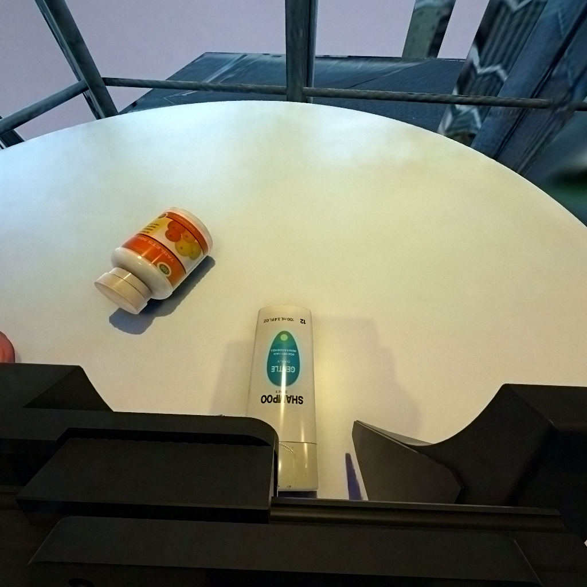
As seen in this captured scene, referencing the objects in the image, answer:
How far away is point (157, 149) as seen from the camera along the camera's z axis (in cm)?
43.6

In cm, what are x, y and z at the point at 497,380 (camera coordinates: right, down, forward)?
(15.7, 6.7, 19.6)

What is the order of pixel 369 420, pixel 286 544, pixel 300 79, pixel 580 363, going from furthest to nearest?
pixel 300 79, pixel 580 363, pixel 369 420, pixel 286 544

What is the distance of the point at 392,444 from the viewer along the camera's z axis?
0.095 metres

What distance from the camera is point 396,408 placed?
0.184m

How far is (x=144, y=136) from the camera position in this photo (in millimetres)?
470

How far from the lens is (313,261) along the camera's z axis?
274 mm

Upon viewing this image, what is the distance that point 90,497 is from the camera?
29 millimetres

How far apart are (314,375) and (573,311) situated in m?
0.248

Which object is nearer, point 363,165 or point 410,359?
point 410,359

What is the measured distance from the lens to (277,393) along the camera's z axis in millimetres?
162

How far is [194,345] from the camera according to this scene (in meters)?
0.214

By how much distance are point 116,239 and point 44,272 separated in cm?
7.4

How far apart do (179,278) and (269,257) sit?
94 mm

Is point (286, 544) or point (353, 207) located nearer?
point (286, 544)

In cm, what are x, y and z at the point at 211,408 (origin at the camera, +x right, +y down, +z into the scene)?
(-5.9, 8.3, 18.4)

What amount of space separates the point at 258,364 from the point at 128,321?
0.449 ft
